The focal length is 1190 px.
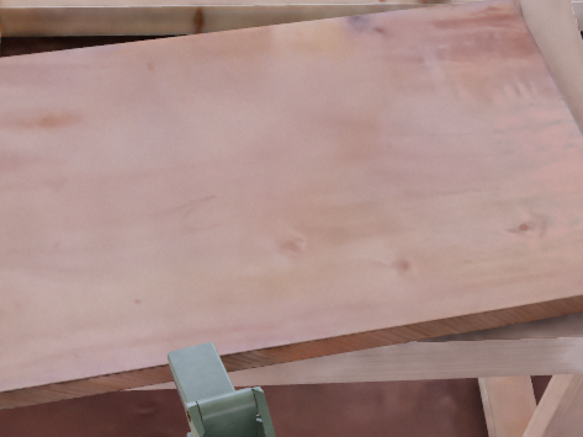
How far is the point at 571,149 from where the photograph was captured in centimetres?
74.4

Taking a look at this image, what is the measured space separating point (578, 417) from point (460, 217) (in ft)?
0.626

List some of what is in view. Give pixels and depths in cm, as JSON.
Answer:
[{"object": "light brown wooden board", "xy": [35, 252], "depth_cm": 66.9}]

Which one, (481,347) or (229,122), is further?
(229,122)

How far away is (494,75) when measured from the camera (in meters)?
0.783

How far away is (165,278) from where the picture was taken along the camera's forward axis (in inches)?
26.09

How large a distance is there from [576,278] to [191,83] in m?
0.268

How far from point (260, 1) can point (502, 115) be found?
0.496m

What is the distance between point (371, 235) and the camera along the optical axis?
27.21 inches

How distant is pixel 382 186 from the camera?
2.348 feet

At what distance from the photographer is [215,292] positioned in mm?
659

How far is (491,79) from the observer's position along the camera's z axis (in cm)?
78.0

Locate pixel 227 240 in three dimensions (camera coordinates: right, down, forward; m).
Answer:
(-0.037, 0.013, 0.682)

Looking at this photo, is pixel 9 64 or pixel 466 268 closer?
pixel 466 268

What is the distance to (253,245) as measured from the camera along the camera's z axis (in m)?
0.681

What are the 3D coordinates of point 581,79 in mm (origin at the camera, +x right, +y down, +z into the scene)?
(195, -94, 812)

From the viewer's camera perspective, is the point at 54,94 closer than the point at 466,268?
No

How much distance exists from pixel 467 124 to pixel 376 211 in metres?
0.095
